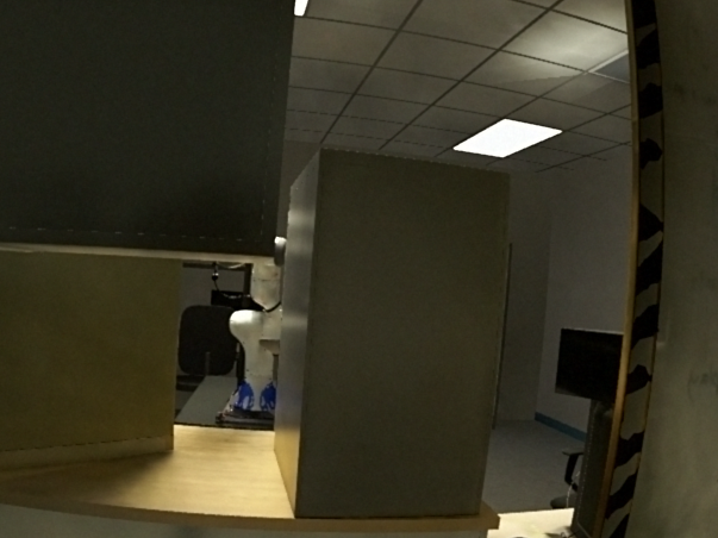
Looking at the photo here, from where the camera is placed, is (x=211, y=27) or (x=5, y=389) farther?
(x=5, y=389)

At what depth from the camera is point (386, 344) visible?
107.2cm

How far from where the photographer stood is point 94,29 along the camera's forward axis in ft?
2.124

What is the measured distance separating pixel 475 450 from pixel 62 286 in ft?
3.019

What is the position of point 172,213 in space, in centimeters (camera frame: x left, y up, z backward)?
(21.7, 6.6, -66.6)

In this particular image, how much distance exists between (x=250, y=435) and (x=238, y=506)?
54.5cm

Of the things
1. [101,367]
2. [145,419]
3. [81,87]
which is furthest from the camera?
[145,419]

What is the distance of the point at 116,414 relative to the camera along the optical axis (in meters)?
1.248

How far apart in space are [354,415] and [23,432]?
2.313 ft

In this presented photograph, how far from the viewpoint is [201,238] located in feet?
2.208

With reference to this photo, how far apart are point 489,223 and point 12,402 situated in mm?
1038

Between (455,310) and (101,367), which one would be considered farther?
(101,367)

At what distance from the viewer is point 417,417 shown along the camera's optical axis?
1084mm

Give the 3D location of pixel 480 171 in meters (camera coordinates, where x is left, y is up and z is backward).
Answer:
(-0.234, 0.188, -1.118)

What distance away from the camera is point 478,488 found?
111.2cm

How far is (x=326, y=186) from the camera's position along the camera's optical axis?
105.1 cm

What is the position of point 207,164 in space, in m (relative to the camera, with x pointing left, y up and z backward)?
(0.177, 0.124, -0.676)

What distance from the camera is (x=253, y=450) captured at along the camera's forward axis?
1446 mm

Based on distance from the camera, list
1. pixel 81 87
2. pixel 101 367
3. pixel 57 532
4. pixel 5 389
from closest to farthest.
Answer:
1. pixel 81 87
2. pixel 57 532
3. pixel 5 389
4. pixel 101 367

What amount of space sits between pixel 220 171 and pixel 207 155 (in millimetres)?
26

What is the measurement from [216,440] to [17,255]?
72.4cm

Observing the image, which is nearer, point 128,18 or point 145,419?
point 128,18

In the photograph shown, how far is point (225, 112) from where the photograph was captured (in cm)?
68.1
